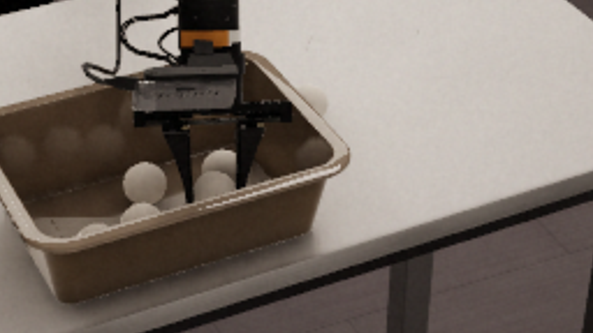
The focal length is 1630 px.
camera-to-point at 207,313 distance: 1.54m.
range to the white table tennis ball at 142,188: 1.52m.
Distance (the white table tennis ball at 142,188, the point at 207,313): 0.13m.
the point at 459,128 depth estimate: 1.67m.
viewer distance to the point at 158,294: 1.45m.
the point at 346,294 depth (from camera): 2.61m.
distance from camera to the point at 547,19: 1.84m.
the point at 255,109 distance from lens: 1.48m.
